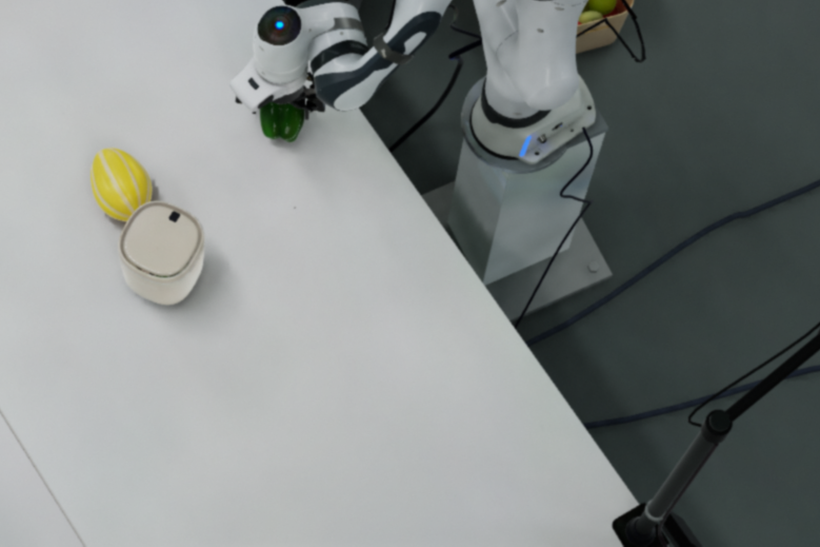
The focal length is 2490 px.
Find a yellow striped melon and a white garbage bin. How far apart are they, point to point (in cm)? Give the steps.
Yellow striped melon: pixel (132, 180), depth ≈ 417.3 cm
White garbage bin: pixel (182, 239), depth ≈ 408.2 cm
Gap in the image plane ≈ 13.5 cm
Depth gap = 417.3 - 408.2 = 9.1 cm
Distance = sqrt(gap in the image plane^2 + depth gap^2) = sqrt(13.5^2 + 9.1^2) = 16.3 cm
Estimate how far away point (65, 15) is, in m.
4.380
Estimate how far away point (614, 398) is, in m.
4.969
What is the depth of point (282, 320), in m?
4.187
